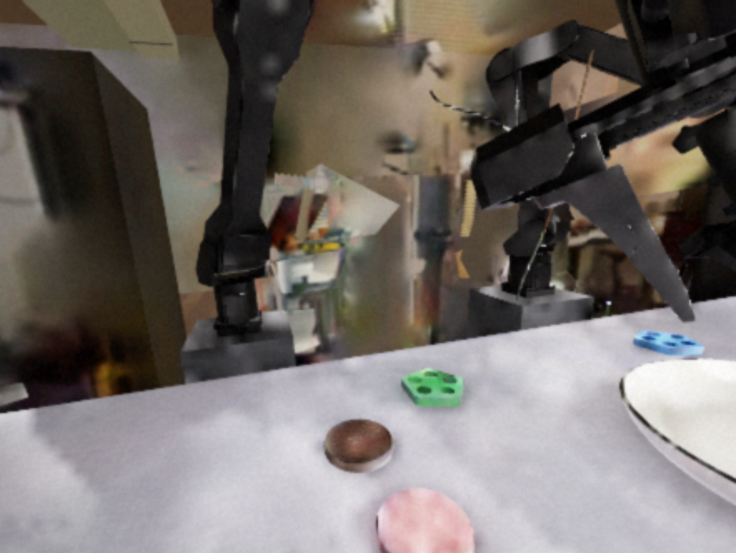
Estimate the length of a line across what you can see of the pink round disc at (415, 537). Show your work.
Real span ≈ 4.5 cm
Opposite edges: (376, 537), (474, 537)
Apparent span = 474 - 376 = 98 px
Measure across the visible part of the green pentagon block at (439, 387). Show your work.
Real span ≈ 5.0 cm
Opposite edges: (401, 387), (462, 387)
Apparent span = 462 - 401 = 61 px
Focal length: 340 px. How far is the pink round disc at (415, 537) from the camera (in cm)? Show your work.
Depth = focal length · real span / apparent span = 340 · 4.5 / 98 = 15.6 cm
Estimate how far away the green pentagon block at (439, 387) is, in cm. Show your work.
Depth = focal length · real span / apparent span = 340 · 5.0 / 61 = 27.9 cm
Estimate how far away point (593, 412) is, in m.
0.252
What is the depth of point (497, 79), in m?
0.544
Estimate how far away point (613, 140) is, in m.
0.139
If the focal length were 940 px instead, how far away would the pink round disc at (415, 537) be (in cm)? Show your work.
Depth = focal length · real span / apparent span = 940 · 4.5 / 98 = 43.2 cm
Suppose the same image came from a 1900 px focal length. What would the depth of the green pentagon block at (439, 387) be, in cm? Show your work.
Depth = focal length · real span / apparent span = 1900 · 5.0 / 61 = 155.7 cm
